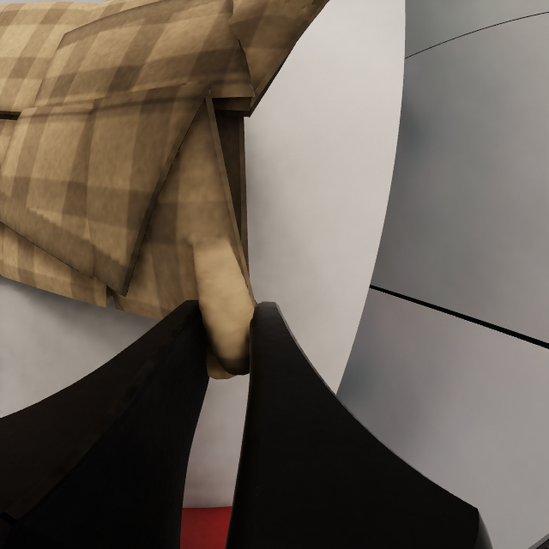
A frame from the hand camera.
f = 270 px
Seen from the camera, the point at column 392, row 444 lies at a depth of 28.5 cm.
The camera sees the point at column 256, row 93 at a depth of 7.6 cm.
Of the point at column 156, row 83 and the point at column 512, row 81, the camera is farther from the point at column 512, row 81.
